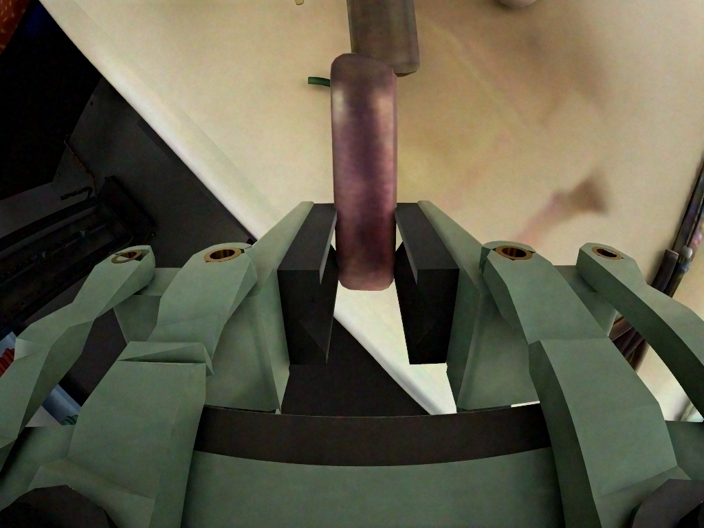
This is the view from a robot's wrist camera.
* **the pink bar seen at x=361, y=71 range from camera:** 7.9 cm.
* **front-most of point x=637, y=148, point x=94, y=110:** Point x=637, y=148.
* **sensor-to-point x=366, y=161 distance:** 8.9 cm.
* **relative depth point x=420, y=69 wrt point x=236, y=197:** -2.9 cm.
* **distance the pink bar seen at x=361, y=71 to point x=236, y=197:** 9.7 cm.
